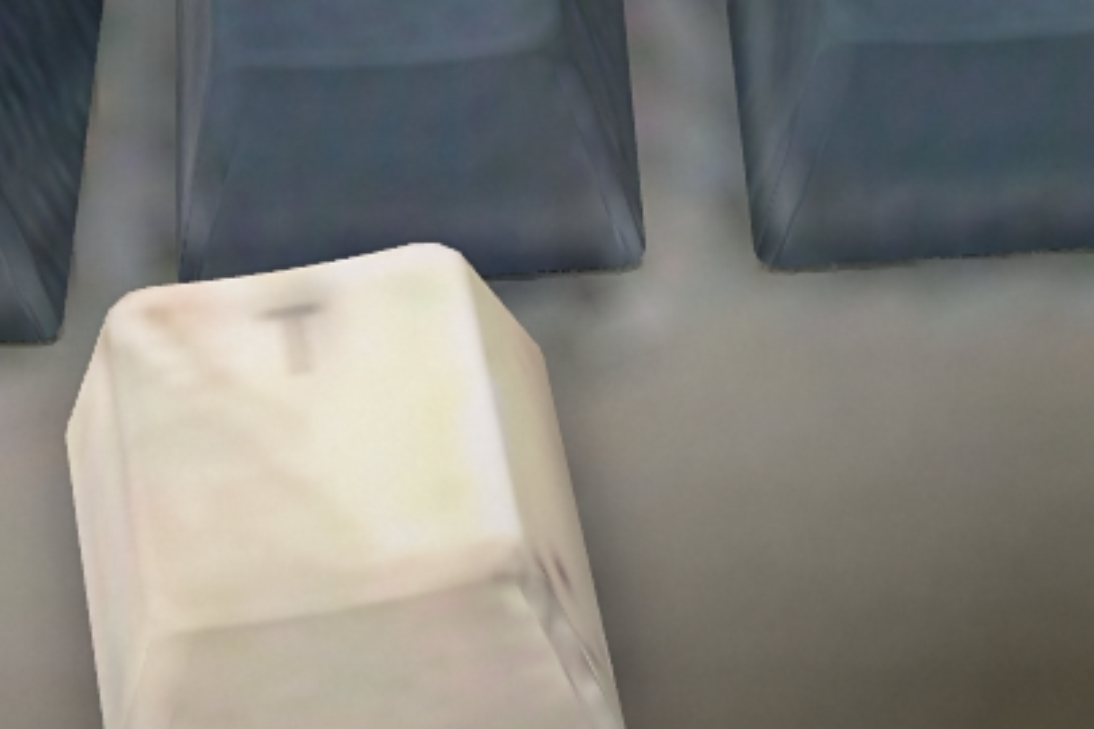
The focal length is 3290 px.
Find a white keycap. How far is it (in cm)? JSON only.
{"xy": [357, 633], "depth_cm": 11.2}
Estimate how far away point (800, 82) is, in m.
0.124
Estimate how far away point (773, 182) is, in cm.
12.7
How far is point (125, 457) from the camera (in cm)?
11.3
